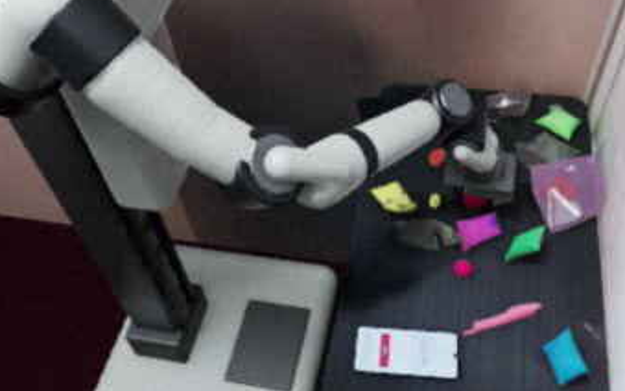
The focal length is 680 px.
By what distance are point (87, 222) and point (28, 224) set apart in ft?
3.322

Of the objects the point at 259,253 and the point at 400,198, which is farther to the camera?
the point at 259,253

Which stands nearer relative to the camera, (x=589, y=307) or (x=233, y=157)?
(x=233, y=157)

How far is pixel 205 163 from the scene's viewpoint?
2.262ft

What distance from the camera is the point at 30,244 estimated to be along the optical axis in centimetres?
201.4

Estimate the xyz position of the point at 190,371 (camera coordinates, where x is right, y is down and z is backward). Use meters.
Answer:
(-0.266, 0.385, -1.501)

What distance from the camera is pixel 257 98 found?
1.437 metres

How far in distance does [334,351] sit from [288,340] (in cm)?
56.3

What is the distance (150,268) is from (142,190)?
1.048 feet

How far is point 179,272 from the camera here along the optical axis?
1405mm

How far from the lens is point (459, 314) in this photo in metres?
0.989

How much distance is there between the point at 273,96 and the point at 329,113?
12.1 centimetres

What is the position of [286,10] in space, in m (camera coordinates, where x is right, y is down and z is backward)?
(-0.047, -0.339, -1.235)

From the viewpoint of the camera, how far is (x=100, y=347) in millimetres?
1783

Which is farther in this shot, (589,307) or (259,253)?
(259,253)

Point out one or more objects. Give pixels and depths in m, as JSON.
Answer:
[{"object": "translucent purple plastic bag", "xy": [583, 185], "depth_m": 1.056}, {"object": "grey-brown packet", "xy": [404, 233], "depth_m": 1.061}, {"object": "blue rectangular packet", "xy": [561, 347], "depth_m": 0.908}, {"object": "phone", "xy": [426, 349], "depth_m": 0.951}, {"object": "dark grey packet", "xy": [544, 146], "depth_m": 1.155}]

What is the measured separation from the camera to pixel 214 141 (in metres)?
0.679

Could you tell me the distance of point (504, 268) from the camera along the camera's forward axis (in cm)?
103.0
